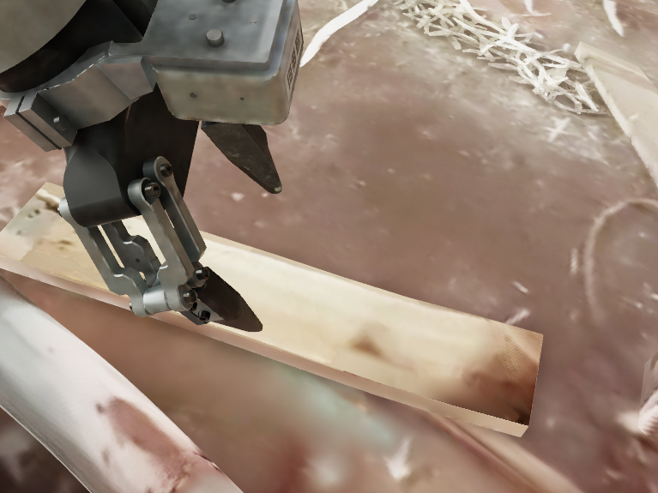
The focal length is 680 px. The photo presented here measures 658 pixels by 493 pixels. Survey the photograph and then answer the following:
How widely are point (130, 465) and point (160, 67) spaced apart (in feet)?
0.52

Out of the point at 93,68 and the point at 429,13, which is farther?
the point at 429,13

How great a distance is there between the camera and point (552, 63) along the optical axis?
0.57 m

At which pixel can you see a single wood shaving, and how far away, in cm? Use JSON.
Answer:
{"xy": [342, 21], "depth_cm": 58.9}

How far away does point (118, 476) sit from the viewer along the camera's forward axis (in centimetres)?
27.7

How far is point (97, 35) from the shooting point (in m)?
0.22

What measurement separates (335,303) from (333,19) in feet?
1.01

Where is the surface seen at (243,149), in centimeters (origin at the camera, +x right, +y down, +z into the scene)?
(-4.3, -4.9, 34.4)

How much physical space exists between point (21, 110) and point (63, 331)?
0.13 meters

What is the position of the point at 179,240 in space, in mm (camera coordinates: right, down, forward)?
(-55, -2, 254)

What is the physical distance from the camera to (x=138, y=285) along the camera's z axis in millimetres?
266

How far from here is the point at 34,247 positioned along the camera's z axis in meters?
0.39

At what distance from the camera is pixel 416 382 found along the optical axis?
355 millimetres

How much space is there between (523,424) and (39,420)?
0.743ft

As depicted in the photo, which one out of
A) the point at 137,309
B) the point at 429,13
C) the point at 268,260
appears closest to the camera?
the point at 137,309

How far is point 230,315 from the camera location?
0.961ft

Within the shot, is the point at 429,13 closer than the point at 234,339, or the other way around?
the point at 234,339

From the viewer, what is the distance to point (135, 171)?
246mm
